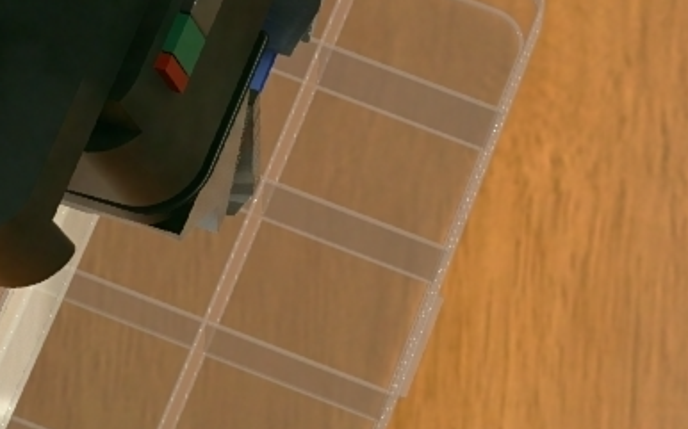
**Does the camera see the surface at [52, 24] from a shorter distance than the surface at [507, 399]? (Y/N)**
Y.

**Please identify which of the surface at [524, 387] and the surface at [163, 6] is nearest the camera.**
The surface at [163, 6].

**How far back from the lens is the surface at [453, 385] (mm)?**
391 mm.

**Report the depth value at the surface at [517, 127]. Report lengths in mm.**
402 mm.

